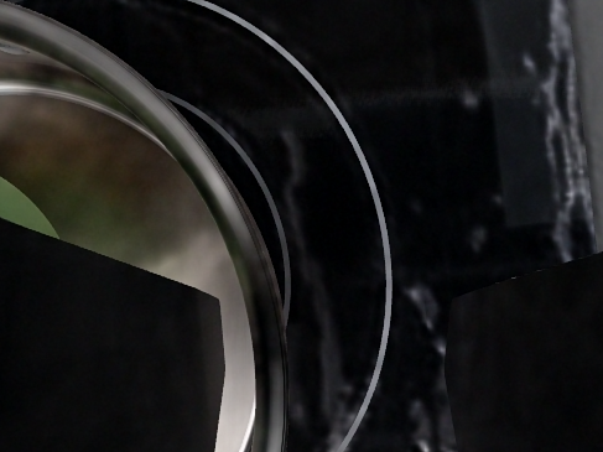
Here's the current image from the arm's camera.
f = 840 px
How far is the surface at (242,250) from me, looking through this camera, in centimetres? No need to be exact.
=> 10 centimeters
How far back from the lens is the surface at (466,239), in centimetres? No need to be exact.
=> 12 centimeters
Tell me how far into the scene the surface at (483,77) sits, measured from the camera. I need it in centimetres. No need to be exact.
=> 12 centimeters
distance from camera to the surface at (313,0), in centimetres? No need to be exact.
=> 12 centimeters
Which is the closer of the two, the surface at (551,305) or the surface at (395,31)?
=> The surface at (551,305)
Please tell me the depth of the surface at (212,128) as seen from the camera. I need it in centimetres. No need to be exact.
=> 13 centimeters
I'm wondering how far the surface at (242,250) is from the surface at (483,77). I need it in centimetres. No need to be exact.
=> 5 centimeters
